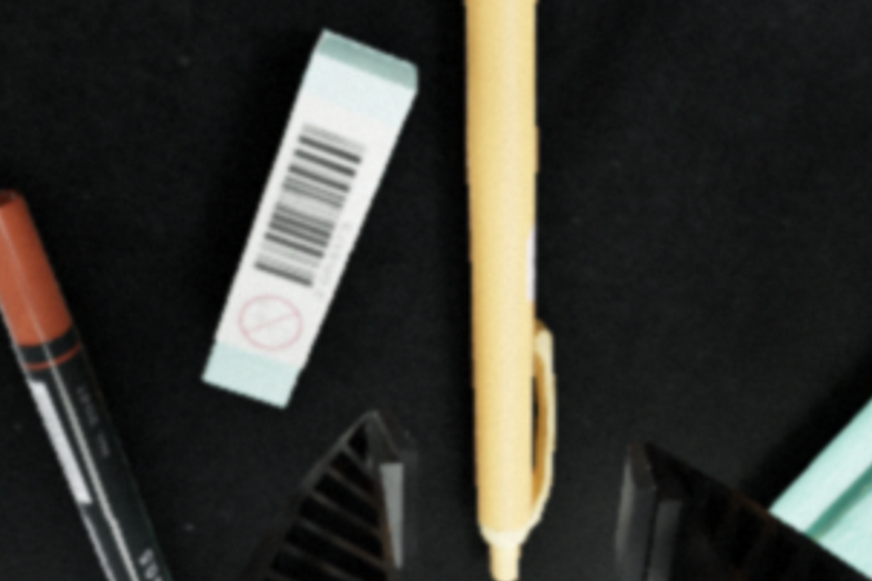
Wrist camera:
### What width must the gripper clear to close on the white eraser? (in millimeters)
About 15 mm, judging by the image.

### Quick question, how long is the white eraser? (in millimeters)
About 60 mm.

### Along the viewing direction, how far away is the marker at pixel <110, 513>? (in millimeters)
It's about 156 mm away.

